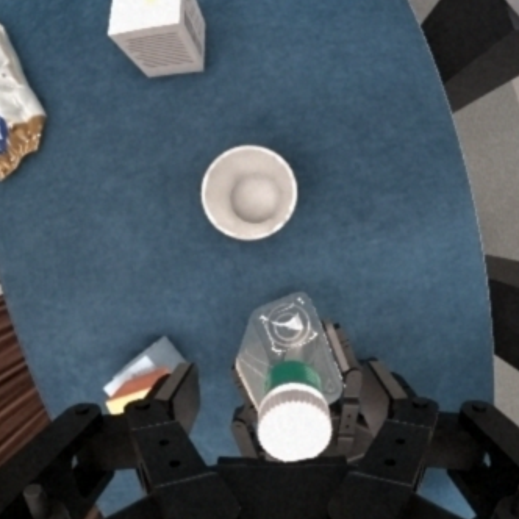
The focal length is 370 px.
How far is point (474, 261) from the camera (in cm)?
37.3
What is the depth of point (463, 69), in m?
0.473
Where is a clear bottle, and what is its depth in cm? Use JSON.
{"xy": [271, 336], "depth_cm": 23.9}
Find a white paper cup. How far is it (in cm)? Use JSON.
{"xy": [244, 188], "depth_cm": 36.1}
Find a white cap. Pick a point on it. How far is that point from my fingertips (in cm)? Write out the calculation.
Where the fingertips would meet: at (280, 385), depth ≈ 15.0 cm
White cap: at (282, 418), depth ≈ 16.9 cm
Ahead = object depth − fingertip depth = 16.9 − 15.0 = 1.9 cm
Right of the fingertips ≈ 0.2 cm
Down from the fingertips ≈ 2.1 cm
Distance = √(ahead² + right² + down²) = √(1.9² + 0.2² + 2.1²) = 2.8 cm
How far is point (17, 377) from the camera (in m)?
0.641
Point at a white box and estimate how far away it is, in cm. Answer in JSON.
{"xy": [169, 7], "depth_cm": 23.2}
